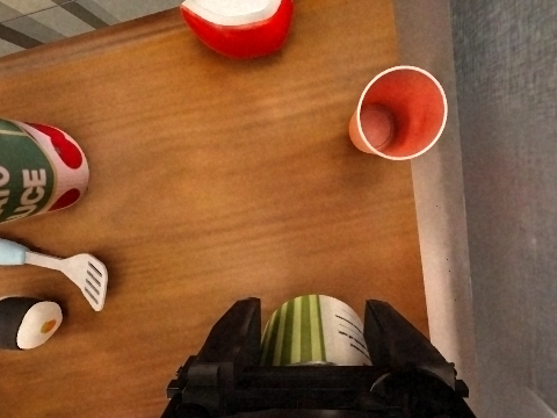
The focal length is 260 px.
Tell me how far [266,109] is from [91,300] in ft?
0.603

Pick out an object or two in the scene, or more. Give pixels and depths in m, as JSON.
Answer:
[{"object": "sushi", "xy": [30, 317], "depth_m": 0.192}, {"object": "pink plastic cup", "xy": [386, 120], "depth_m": 0.166}]

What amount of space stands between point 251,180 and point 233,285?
0.265ft

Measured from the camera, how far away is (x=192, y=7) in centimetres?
14.2

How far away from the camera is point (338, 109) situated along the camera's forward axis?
0.170 m

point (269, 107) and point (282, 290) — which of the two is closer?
point (269, 107)

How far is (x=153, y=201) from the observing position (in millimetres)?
196

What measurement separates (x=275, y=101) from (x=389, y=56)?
0.260 ft

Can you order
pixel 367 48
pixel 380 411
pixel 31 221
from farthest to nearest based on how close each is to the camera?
pixel 31 221
pixel 367 48
pixel 380 411

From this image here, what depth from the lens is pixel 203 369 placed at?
0.084 m

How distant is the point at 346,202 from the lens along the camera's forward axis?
0.180m

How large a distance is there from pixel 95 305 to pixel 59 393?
0.107 metres

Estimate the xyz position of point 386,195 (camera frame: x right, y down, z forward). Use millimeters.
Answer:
(79, -9, 176)

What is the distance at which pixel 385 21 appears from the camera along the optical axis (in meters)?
0.157

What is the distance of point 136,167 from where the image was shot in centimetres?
19.2

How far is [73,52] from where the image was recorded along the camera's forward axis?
7.21 inches

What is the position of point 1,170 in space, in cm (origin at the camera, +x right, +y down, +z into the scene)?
(-13.5, -1.9, 14.3)

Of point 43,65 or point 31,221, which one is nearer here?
point 43,65
